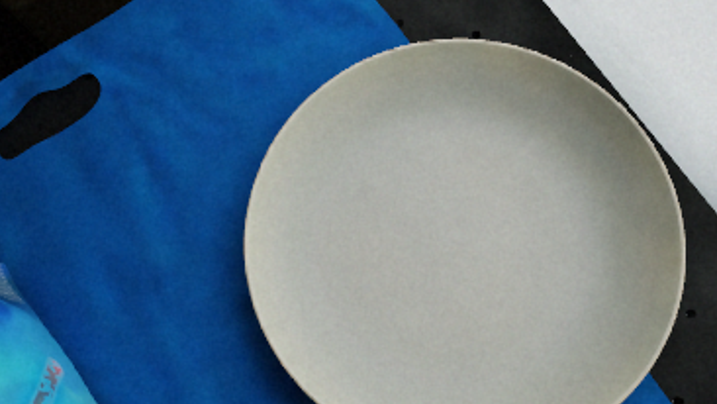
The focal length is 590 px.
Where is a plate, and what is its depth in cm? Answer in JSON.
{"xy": [416, 271], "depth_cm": 30.2}
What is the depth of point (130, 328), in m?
0.32
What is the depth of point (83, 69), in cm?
34.7
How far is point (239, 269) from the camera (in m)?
0.32
